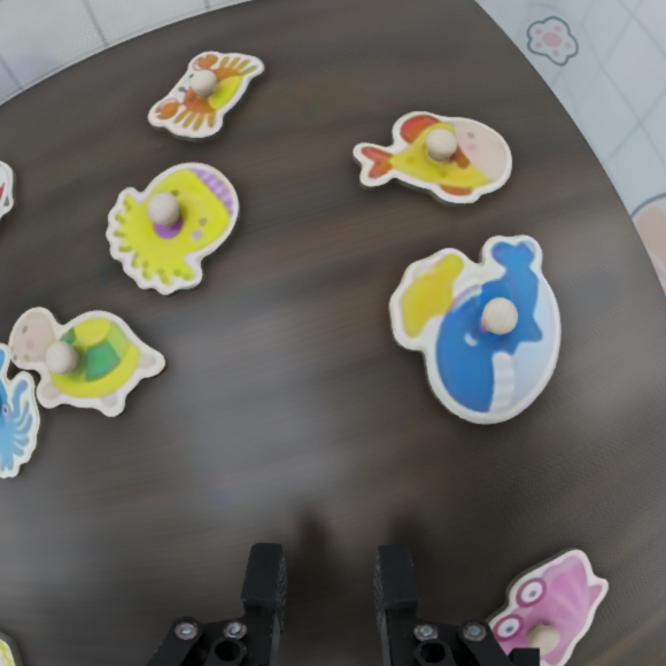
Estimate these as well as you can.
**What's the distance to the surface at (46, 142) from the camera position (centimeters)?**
About 15.8 centimeters.

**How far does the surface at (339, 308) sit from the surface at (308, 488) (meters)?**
Approximately 0.064 meters.

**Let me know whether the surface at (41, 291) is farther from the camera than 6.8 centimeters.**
yes

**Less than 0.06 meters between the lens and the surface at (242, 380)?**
no

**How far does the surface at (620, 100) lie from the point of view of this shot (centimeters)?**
Around 26.1 centimeters.

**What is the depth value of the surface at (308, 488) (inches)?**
Around 5.1 inches.

